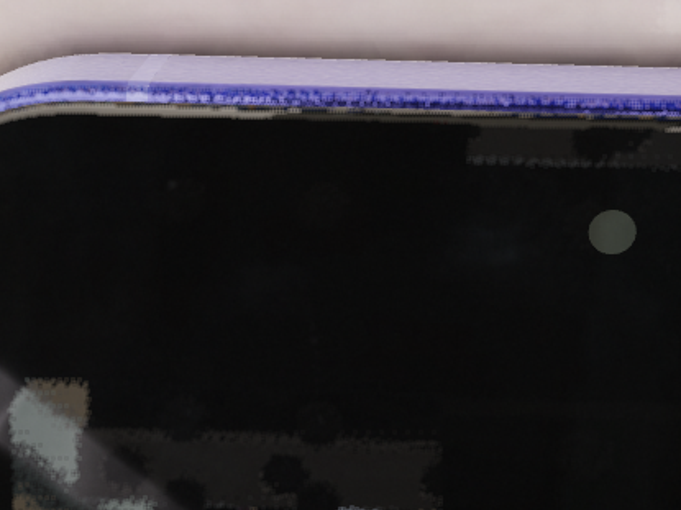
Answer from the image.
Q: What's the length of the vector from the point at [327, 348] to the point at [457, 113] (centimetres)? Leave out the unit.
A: 1.6
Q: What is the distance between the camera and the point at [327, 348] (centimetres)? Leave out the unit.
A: 8.8
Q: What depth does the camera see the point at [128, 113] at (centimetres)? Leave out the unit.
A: 8.4
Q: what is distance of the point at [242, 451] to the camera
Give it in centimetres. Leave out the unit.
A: 9.1
